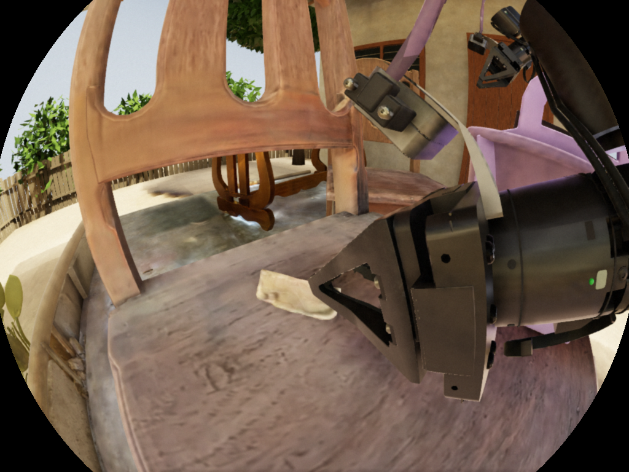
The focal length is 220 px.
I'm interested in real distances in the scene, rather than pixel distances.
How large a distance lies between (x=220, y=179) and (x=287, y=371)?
176.8 centimetres

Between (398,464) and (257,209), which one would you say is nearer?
(398,464)

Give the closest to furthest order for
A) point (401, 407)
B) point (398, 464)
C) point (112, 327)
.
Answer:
point (398, 464), point (401, 407), point (112, 327)

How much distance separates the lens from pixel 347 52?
0.920ft

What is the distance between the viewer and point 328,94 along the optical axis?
33.2 cm

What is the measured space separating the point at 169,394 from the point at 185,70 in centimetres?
26.9

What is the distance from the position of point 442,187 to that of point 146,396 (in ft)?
2.648

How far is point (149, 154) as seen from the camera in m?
0.154

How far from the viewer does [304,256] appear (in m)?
0.251

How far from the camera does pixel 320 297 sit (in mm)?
127

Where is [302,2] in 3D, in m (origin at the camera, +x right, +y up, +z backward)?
(-0.019, 0.362, -0.210)

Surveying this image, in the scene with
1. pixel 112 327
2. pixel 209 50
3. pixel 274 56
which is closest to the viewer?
pixel 112 327

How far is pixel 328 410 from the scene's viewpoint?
0.325 ft

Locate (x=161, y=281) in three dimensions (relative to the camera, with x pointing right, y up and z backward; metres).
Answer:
(-0.158, -0.047, -0.190)

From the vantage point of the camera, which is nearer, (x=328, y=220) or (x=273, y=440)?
(x=273, y=440)

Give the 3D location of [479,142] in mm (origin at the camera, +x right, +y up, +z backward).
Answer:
(127, 72, -129)

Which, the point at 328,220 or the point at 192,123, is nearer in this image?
the point at 192,123

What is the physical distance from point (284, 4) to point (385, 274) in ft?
1.215

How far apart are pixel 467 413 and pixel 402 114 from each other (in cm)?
16.5

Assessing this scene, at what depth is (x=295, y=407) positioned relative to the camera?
101mm

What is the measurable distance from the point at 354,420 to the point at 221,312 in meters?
0.128

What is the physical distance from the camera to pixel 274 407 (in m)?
0.100

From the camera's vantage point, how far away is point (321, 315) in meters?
0.168
